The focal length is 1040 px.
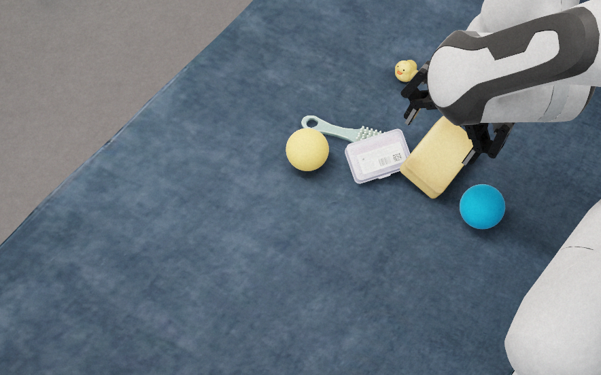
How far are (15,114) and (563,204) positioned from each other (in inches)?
64.73

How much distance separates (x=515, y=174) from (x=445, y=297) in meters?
0.23

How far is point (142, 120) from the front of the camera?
5.464ft

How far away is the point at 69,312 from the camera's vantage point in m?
1.48

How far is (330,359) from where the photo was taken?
1.40m

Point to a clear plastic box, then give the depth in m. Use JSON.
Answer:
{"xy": [364, 158], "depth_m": 1.535}

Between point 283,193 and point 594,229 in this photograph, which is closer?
point 594,229

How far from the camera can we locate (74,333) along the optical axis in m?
1.46

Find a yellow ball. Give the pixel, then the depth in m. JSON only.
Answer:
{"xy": [311, 142], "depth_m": 1.529}

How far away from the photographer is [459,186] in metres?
1.53

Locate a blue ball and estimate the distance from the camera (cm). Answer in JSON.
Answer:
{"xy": [483, 212], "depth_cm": 144.2}

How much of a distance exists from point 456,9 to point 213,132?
1.518 feet

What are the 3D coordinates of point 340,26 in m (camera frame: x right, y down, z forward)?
(0.068, -0.270, 1.742)

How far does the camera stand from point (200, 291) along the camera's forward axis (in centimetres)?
147.4

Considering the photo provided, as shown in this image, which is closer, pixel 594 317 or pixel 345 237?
pixel 594 317

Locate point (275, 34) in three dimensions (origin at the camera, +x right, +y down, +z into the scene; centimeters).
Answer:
(-4.3, -25.7, 174.5)

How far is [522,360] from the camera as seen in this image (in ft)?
3.19

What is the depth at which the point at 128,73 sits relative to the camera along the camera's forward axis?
2.73 m

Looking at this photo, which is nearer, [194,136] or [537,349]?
[537,349]

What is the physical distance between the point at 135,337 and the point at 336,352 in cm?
28.1
